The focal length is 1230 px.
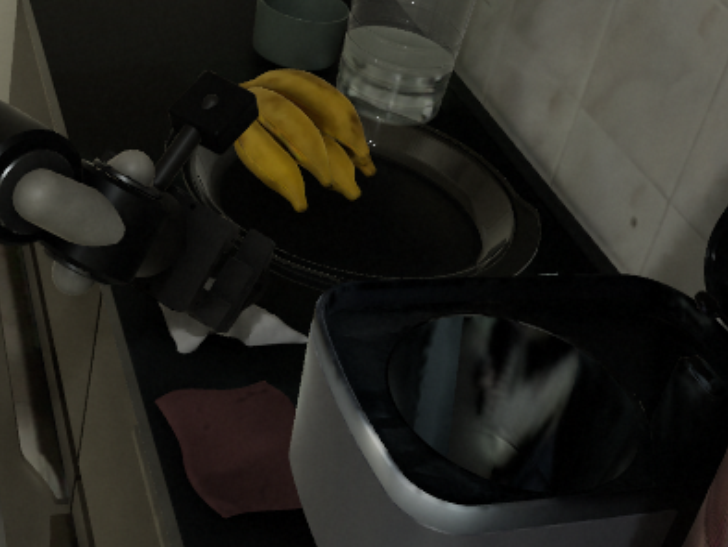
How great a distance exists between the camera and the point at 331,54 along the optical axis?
1.311m

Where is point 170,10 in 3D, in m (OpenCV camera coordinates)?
(-0.214, -0.292, 1.358)

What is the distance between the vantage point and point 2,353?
166.6cm

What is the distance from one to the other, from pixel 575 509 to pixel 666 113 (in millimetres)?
588

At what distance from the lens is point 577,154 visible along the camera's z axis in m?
1.103

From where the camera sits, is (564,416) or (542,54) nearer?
(564,416)

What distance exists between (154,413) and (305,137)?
32.0cm

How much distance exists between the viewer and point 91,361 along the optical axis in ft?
3.552

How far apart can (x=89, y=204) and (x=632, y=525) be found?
0.320m

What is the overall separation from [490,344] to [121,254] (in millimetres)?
212

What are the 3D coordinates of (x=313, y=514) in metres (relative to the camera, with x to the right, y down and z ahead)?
(-0.021, 0.103, 0.530)

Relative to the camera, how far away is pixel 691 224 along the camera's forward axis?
953 mm

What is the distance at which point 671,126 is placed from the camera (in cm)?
97.4

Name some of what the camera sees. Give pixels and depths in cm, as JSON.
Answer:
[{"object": "pink sponge cloth", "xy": [217, 449], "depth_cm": 80.2}, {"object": "clear plastic container", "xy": [407, 45], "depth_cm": 118.6}]

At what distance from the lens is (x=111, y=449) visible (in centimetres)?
100.0

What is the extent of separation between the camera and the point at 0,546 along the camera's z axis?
1.785 m
